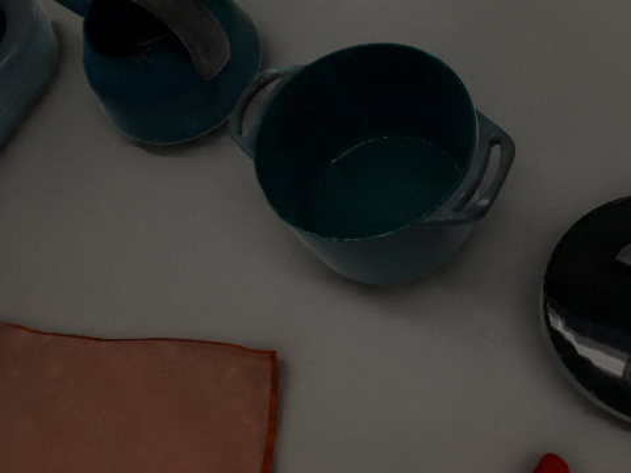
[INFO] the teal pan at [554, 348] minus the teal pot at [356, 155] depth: -0.100 metres
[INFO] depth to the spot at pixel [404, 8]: 0.419 metres
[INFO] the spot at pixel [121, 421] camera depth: 0.361 metres
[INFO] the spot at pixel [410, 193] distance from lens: 0.361 metres
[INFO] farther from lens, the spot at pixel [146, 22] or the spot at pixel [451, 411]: the spot at pixel [146, 22]
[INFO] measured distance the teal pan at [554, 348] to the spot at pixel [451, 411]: 0.064 metres
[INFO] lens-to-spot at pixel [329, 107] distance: 0.350 metres
